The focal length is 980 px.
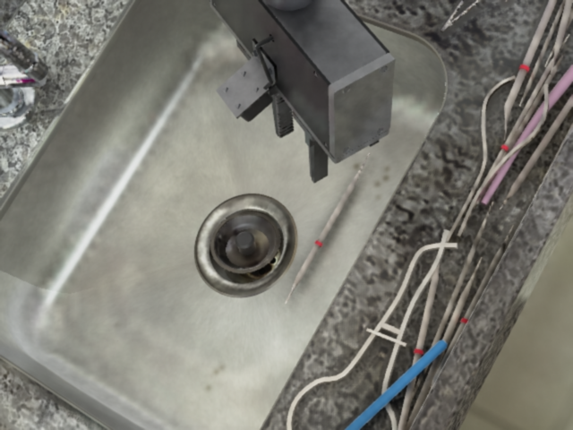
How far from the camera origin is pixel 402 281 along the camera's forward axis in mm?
698

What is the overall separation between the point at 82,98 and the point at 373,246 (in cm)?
30.9

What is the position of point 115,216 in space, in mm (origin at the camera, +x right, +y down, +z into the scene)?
(-163, 1, 933)

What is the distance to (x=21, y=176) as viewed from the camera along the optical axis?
2.744ft

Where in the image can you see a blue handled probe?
(372,408)

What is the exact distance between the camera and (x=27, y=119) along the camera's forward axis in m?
0.855

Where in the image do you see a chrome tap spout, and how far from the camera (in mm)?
(21, 53), 692 mm

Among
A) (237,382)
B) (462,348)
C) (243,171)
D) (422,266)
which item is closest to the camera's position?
(462,348)

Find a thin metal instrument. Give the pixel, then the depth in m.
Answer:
(545,114), 0.698 m

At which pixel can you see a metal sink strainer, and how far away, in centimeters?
(234, 245), 90.3 centimeters

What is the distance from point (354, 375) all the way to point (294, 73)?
0.219 metres

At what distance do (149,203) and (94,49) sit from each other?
15.5cm

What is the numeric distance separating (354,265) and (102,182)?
318 millimetres

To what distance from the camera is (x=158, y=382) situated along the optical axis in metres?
0.858

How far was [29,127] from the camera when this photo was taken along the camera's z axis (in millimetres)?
852

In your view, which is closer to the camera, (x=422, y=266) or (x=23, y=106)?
(x=422, y=266)

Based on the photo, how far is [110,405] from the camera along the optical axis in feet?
2.744

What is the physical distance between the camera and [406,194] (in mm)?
721

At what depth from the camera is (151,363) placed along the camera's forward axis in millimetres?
868

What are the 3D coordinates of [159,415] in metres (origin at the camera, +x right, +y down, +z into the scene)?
(-0.108, 0.171, 0.840)

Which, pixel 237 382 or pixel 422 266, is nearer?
pixel 422 266
